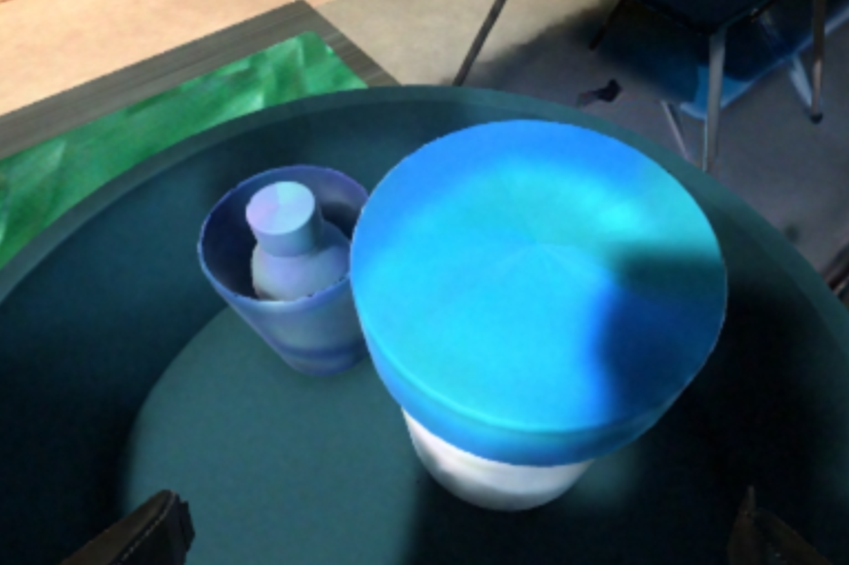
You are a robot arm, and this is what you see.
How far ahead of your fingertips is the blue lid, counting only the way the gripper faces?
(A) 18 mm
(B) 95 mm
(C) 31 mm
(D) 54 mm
C
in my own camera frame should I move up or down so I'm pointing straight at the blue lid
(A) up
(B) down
A
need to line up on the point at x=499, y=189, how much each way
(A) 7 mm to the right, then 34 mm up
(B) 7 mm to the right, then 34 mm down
A
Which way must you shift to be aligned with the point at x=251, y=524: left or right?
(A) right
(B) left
B
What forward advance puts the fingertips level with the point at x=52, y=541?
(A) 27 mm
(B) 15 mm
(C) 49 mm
C
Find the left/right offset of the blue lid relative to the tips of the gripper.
10 mm to the right
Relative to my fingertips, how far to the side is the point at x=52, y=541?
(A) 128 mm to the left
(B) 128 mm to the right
A
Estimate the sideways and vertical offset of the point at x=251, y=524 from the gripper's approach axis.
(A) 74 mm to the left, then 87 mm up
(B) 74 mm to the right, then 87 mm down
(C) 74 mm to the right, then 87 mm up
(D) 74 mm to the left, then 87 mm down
D
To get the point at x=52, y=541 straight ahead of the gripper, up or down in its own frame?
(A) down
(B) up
A
